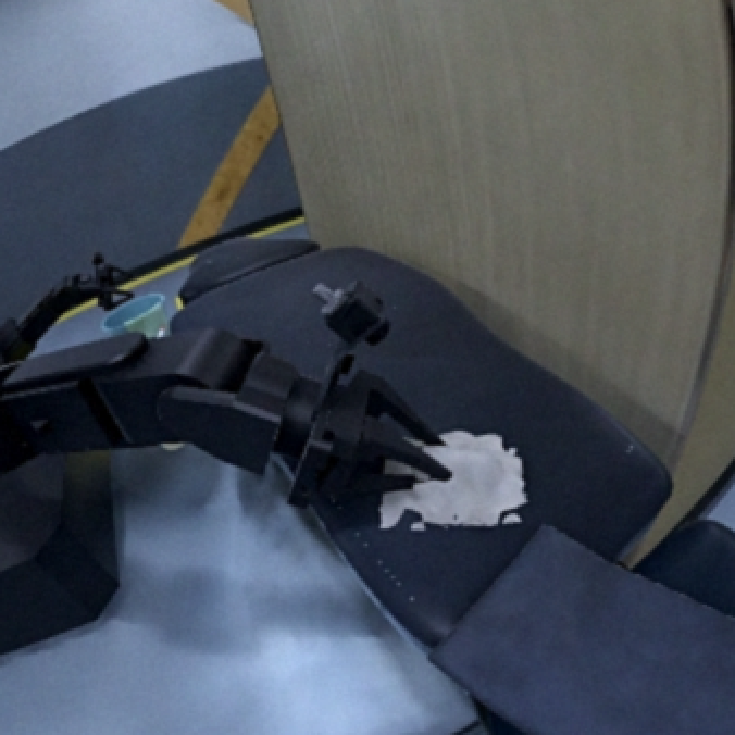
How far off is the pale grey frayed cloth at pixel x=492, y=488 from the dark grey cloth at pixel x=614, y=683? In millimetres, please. 157 millimetres
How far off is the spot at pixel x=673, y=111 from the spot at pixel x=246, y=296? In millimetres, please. 618 millimetres
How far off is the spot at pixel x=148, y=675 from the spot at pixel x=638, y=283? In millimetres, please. 914 millimetres
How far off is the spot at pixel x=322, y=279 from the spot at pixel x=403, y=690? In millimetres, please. 638 millimetres
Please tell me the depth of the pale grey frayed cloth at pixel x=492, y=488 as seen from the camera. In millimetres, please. 301 millimetres
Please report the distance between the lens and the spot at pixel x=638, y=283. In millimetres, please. 399 millimetres
